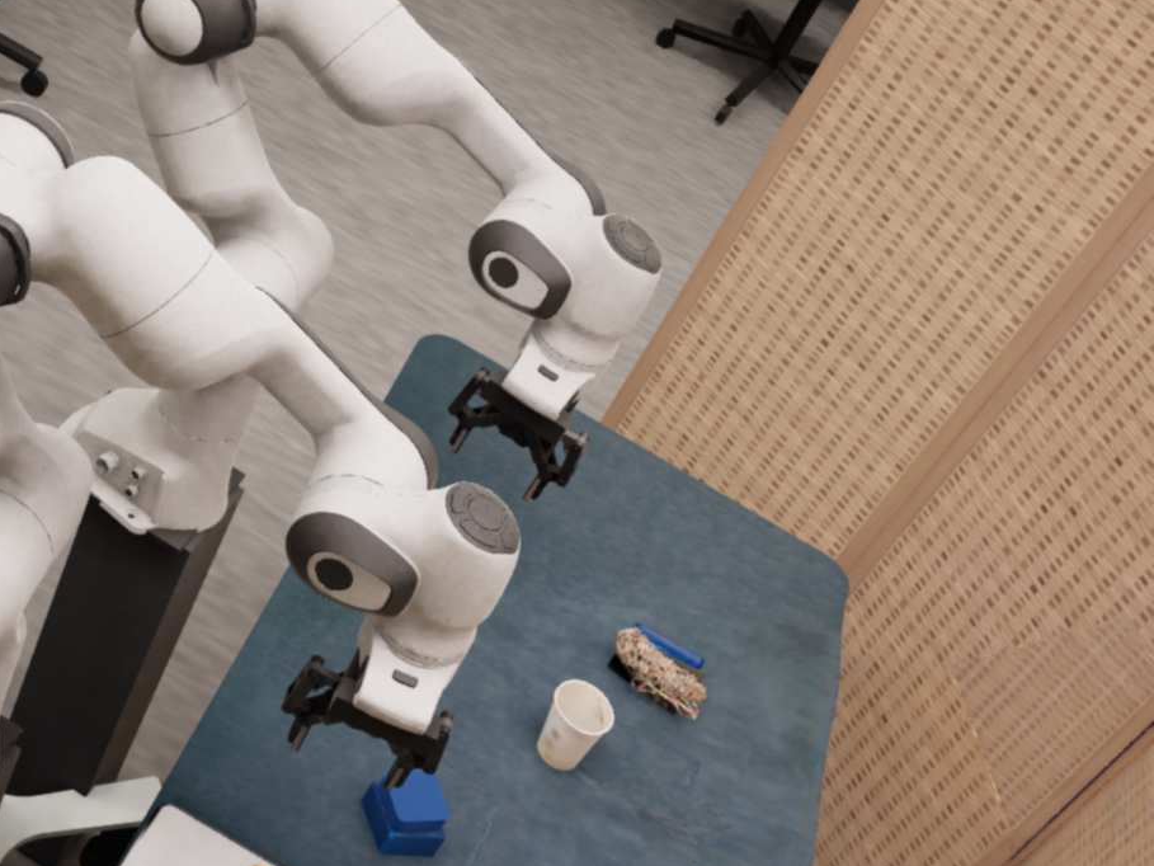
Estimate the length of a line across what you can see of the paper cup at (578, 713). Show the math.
Real size ≈ 10.2 cm
Endpoints: (540, 755), (599, 690)
Apparent size = sqrt((599 - 540)^2 + (755 - 690)^2) = 88 px
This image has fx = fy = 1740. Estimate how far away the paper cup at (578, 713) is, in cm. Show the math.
Depth = focal length * real size / apparent size = 1740 * 10.2 / 88 = 201.7 cm
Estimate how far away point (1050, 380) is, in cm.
238.7
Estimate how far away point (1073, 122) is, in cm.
230.4
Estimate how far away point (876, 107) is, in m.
2.52
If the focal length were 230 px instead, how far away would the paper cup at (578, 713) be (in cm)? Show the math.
Depth = focal length * real size / apparent size = 230 * 10.2 / 88 = 26.7 cm
